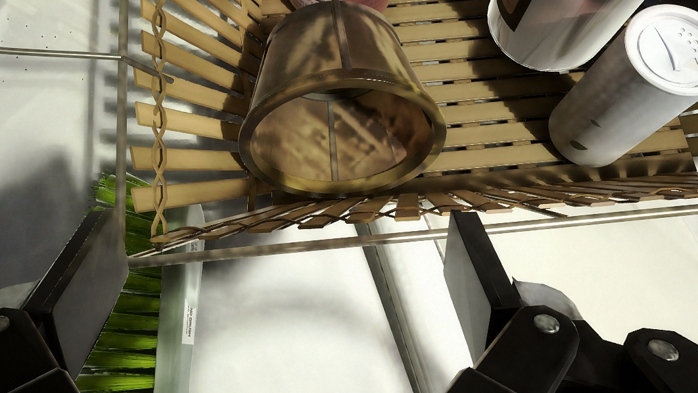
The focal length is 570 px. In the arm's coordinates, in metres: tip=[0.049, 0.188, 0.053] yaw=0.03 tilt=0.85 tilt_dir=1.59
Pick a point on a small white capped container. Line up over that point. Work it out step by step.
Small white capped container: at (660, 62)
Where the gripper would land: (292, 244)
Gap right in the image ≈ 0.143 m
Gap up in the image ≈ 0.071 m
Image right, in the arm's axes = (cos(yaw), sin(yaw)) = (cos(0.03), sin(0.03)) = (1.000, 0.030)
Image up, in the arm's axes = (-sin(yaw), cos(yaw)) = (-0.030, 1.000)
Move = gap right × image right + gap up × image up = 0.143 × (1.000, 0.030) + 0.071 × (-0.030, 1.000) = (0.141, 0.075) m
Target = tip + move = (0.049, 0.188) + (0.141, 0.075) = (0.190, 0.263) m
Distance to move = √(0.141² + 0.075²) = 0.160 m
Lined up to begin with (within 0.02 m)? 0.160 ≥ 0.02, so no
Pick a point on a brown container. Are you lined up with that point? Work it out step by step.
Brown container: at (328, 78)
Where the gripper would land: (292, 244)
Gap right in the image ≈ 0.013 m
Gap up in the image ≈ 0.065 m
Image right, in the arm's axes = (cos(yaw), sin(yaw)) = (cos(0.03), sin(0.03)) = (1.000, 0.030)
Image up, in the arm's axes = (-sin(yaw), cos(yaw)) = (-0.030, 1.000)
Move = gap right × image right + gap up × image up = 0.013 × (1.000, 0.030) + 0.065 × (-0.030, 1.000) = (0.011, 0.065) m
Target = tip + move = (0.049, 0.188) + (0.011, 0.065) = (0.060, 0.253) m
Distance to move = √(0.011² + 0.065²) = 0.066 m
Lined up (within 0.02 m)? 0.066 ≥ 0.02, so no
